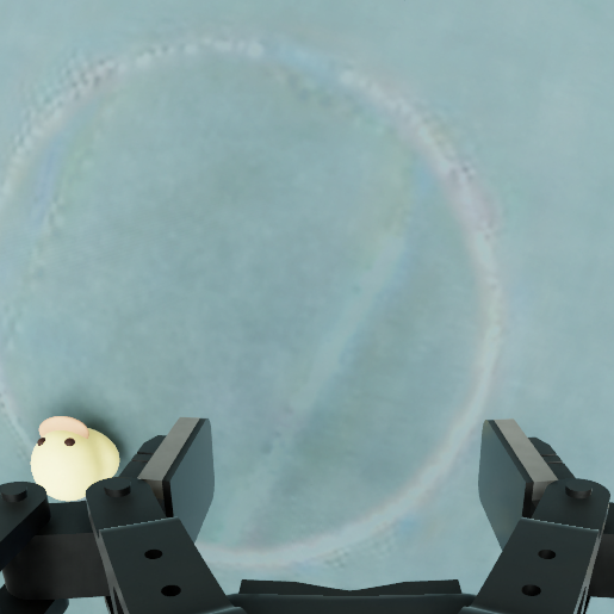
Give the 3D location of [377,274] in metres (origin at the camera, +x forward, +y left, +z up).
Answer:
(0.238, -0.027, 0.012)

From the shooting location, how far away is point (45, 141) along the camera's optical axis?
23.4 centimetres

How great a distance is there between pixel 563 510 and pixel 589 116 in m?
0.177

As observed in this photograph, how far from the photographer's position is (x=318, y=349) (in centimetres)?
24.5

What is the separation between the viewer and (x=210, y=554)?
0.877 ft

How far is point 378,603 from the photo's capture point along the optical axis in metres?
0.078

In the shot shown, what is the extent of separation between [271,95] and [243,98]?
0.034 ft

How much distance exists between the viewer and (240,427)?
0.831 ft

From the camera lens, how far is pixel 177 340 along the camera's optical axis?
0.247 meters

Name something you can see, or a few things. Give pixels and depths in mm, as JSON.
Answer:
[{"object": "small yellow toy", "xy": [60, 456], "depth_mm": 227}]

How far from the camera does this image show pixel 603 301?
23.5 cm

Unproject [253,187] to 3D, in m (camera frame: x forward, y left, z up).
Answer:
(0.233, 0.020, 0.044)

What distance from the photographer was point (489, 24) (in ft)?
0.706

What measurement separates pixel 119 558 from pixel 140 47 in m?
0.202

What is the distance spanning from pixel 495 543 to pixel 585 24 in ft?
0.729
